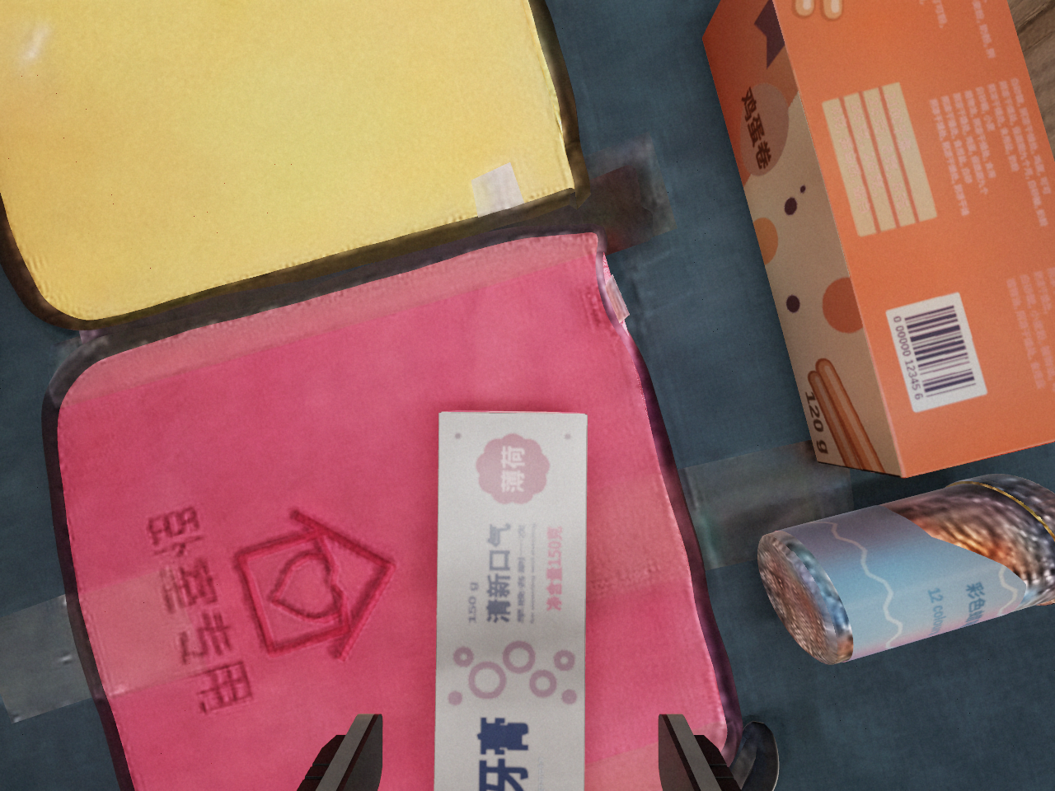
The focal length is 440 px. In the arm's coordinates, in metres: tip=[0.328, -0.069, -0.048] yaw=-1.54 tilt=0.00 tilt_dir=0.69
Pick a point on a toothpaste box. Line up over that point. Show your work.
Toothpaste box: pixel (489, 693)
Where the gripper would land: (522, 672)
Offset right in the picture ~ -0.013 m
Offset up in the picture ~ -0.009 m
Picture right, in the arm's axes = (cos(yaw), sin(yaw)) = (cos(-1.54), sin(-1.54)) = (0.031, -1.000)
Picture up, in the arm's axes = (-sin(yaw), cos(yaw)) = (1.000, 0.031)
Move = offset right * picture right + offset up * picture up = -0.013 * (0.031, -1.000) + (-0.009) * (1.000, 0.031) = (-0.009, 0.013) m
Goal = tip + move = (0.328, -0.069) + (-0.009, 0.013) = (0.319, -0.056) m
Length of the move = sqrt((-0.009)**2 + 0.013**2) = 0.016 m
Already lined up (within 0.02 m)? 0.016 < 0.02, so yes
